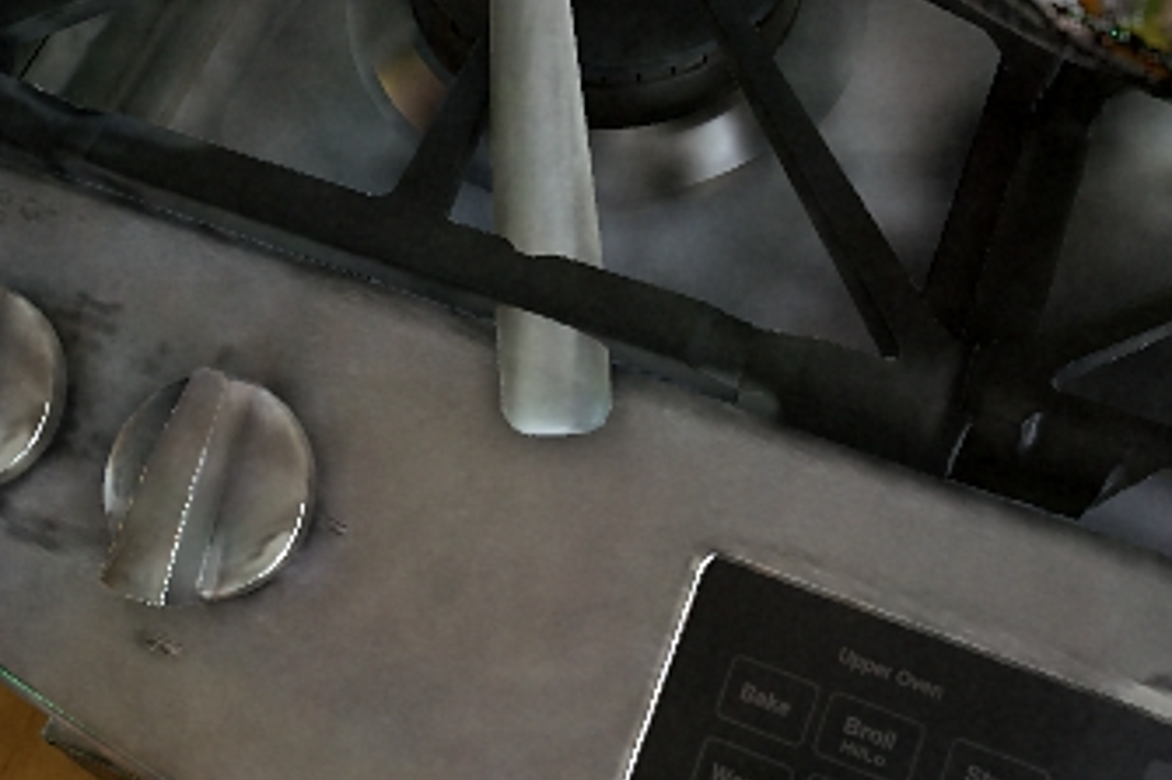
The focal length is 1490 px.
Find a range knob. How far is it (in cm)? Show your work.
Location: (211, 522)
Edge pixels: (203, 604), (218, 371)
Size in the image = sqrt((218 - 203)**2 + (604 - 371)**2) = 233 px
Physical size ~ 5.6 cm
Depth = focal length * physical size / size in the image = 1490 * 5.6 / 233 = 35.8 cm
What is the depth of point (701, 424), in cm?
33.6
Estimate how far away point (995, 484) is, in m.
0.336
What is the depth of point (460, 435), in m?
0.348
